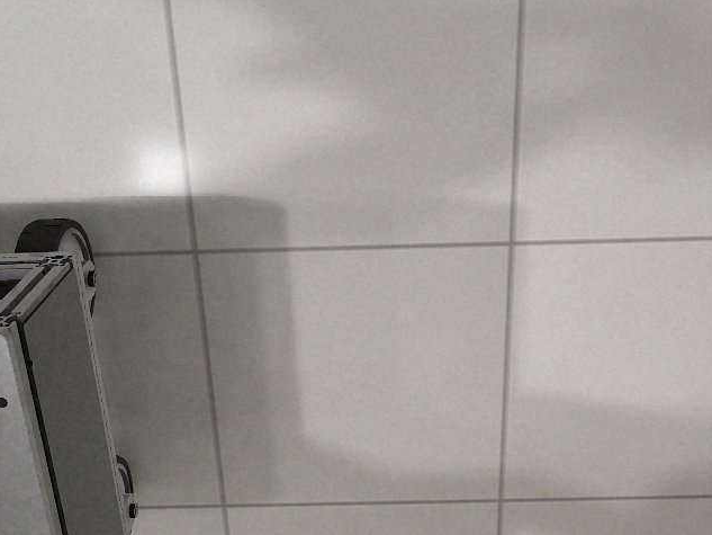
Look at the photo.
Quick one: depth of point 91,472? Depth: 78.7 centimeters.
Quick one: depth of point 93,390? Depth: 80.1 centimeters.
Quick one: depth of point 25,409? Depth: 65.2 centimeters.
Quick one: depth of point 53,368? Depth: 70.4 centimeters.
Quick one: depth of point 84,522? Depth: 76.5 centimeters.
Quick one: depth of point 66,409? Depth: 73.1 centimeters.
